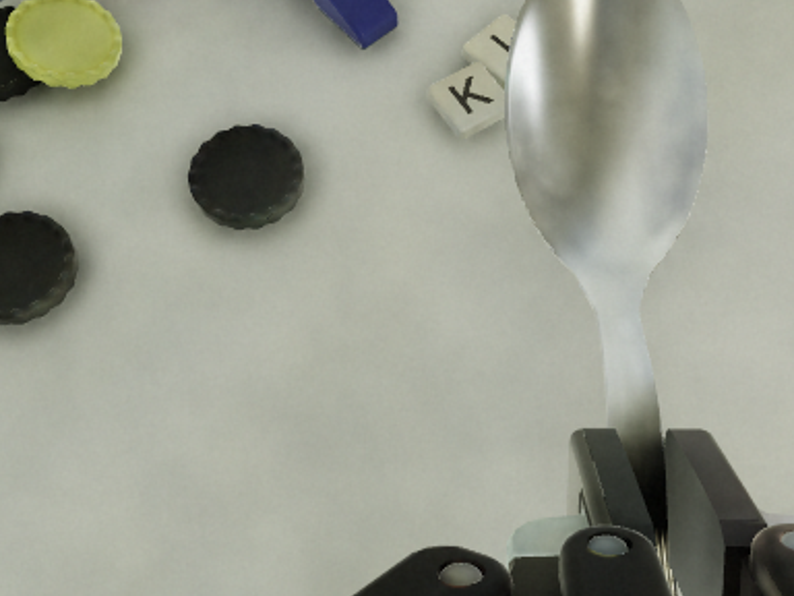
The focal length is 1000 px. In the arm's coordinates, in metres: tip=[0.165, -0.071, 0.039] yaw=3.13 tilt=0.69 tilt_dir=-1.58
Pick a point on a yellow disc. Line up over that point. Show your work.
Yellow disc: pixel (44, 34)
Where the gripper would land: (576, 570)
Offset right in the image ≈ -0.152 m
Offset up in the image ≈ 0.155 m
Image right, in the arm's axes = (cos(yaw), sin(yaw)) = (cos(3.13), sin(3.13)) = (-1.000, 0.012)
Image up, in the arm's axes = (-sin(yaw), cos(yaw)) = (-0.012, -1.000)
Move = offset right · image right + offset up · image up = -0.152 · (-1.000, 0.012) + 0.155 · (-0.012, -1.000) = (0.150, -0.157) m
Goal = tip + move = (0.165, -0.071) + (0.150, -0.157) = (0.315, -0.228) m
Length of the move = √(0.150² + (-0.157)²) = 0.217 m
Lined up to begin with (within 0.02 m)? 0.217 ≥ 0.02, so no
